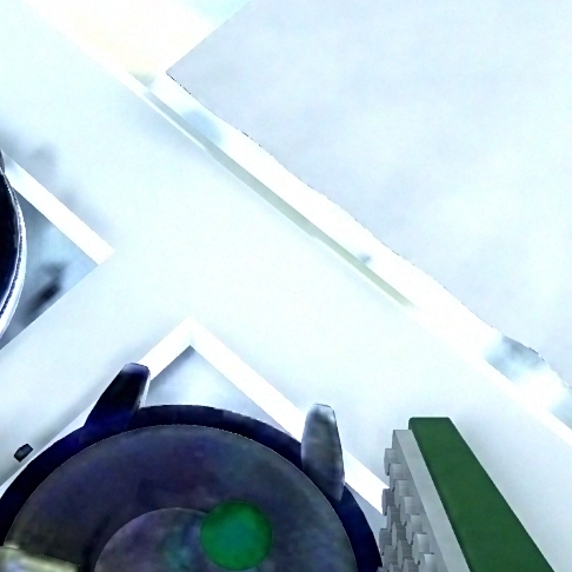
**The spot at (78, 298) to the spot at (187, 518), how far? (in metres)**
0.036

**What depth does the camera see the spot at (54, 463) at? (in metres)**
0.147

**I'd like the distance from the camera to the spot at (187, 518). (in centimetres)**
14.1

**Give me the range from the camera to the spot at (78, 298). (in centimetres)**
15.9

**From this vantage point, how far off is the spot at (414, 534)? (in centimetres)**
11.8

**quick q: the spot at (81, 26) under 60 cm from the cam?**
Yes.

